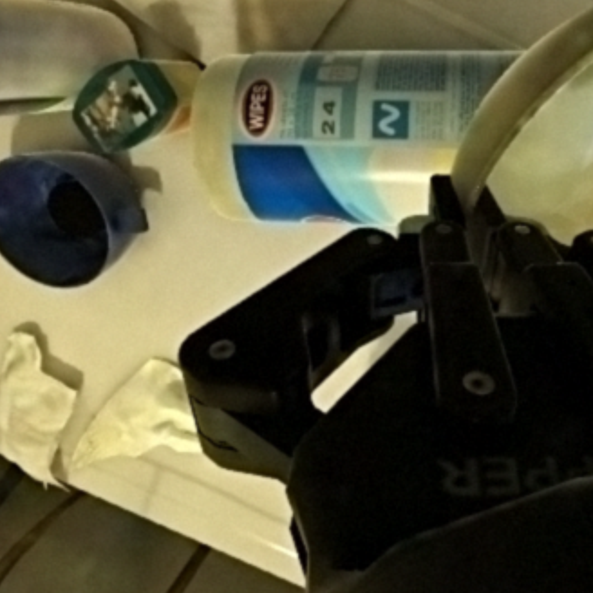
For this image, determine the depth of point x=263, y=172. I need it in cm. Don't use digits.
twenty-seven centimetres

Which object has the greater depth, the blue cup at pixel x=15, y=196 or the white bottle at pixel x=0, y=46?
the blue cup

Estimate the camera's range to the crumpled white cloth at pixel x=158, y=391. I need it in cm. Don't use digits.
forty-nine centimetres

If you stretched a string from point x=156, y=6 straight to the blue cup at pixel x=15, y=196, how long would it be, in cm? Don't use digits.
twenty centimetres

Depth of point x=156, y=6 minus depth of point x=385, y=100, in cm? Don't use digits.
nine centimetres

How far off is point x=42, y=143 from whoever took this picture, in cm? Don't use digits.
forty-three centimetres

